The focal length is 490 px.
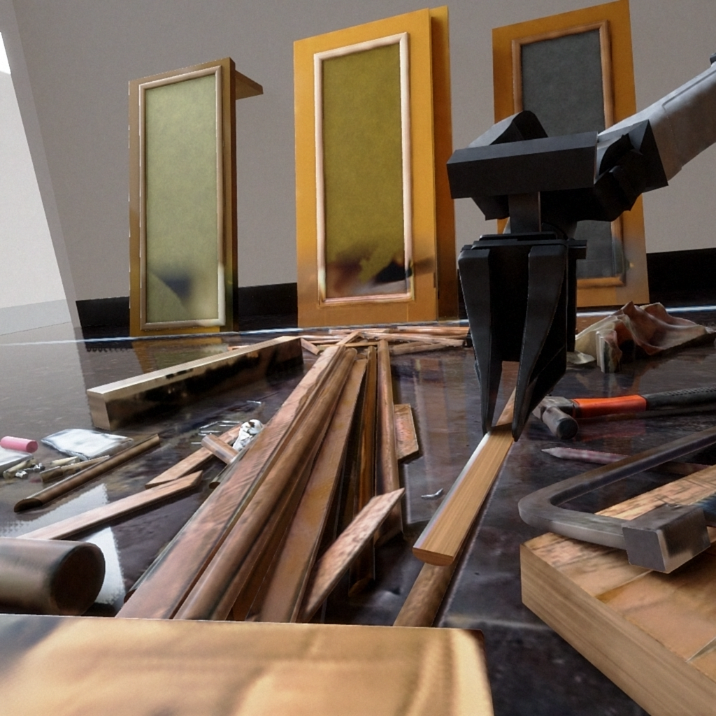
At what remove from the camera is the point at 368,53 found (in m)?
1.30

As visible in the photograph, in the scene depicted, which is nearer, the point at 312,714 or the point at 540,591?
the point at 312,714

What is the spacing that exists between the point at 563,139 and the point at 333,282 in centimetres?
102.6

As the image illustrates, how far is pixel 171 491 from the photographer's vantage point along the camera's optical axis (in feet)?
1.40

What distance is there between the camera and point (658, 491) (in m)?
0.30

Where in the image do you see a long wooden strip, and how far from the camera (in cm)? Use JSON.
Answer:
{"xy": [383, 437], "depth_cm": 49.0}

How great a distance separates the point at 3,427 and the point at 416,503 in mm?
634

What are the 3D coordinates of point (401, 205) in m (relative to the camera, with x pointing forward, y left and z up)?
(1.260, -0.112, 0.390)

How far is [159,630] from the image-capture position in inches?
7.52

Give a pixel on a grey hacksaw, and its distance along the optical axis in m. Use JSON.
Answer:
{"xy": [675, 525], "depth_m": 0.213}

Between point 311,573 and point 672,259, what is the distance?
1.51 meters

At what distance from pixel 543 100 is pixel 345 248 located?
64.9cm

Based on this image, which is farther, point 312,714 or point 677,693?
point 677,693

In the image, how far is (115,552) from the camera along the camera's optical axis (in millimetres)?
354

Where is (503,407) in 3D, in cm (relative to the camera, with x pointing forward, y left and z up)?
(57.7, -17.1, -5.8)

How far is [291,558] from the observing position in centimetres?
28.5

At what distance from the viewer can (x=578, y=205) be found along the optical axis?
40.6cm

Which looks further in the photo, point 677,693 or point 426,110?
point 426,110

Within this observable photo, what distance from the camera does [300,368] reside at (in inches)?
34.93
